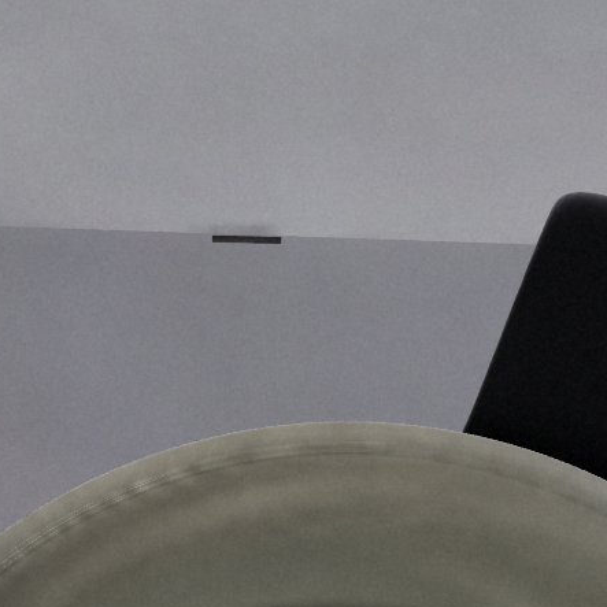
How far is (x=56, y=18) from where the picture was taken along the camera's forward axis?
2.280 ft

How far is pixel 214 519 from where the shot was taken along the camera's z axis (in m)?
0.139

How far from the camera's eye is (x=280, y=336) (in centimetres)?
84.2

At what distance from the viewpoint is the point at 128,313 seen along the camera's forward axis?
0.851m

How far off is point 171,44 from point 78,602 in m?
0.578

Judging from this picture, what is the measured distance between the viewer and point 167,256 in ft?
2.830

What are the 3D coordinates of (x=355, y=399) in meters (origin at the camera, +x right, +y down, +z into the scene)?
(0.026, 0.047, 0.826)

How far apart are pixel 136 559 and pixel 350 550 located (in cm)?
2.6

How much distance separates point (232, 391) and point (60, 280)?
10.8 centimetres

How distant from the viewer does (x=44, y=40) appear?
27.97 inches

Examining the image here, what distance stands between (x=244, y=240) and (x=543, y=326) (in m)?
0.719

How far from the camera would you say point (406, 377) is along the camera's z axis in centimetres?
83.0

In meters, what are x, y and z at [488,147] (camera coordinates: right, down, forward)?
(0.084, -0.071, 0.769)

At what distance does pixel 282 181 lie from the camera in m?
0.811

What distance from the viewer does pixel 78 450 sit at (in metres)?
0.822

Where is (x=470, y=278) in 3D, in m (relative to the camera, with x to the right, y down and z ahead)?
(0.084, -0.012, 0.850)

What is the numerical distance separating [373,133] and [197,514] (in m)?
0.637
